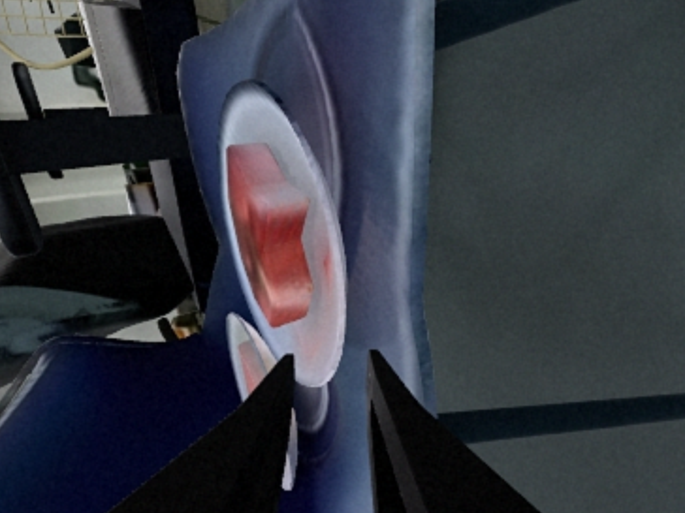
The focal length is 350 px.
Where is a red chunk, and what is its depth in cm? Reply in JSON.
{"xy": [253, 209], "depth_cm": 15.7}
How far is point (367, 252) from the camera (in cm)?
16.5
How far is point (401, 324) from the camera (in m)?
0.16
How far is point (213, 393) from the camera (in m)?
0.43
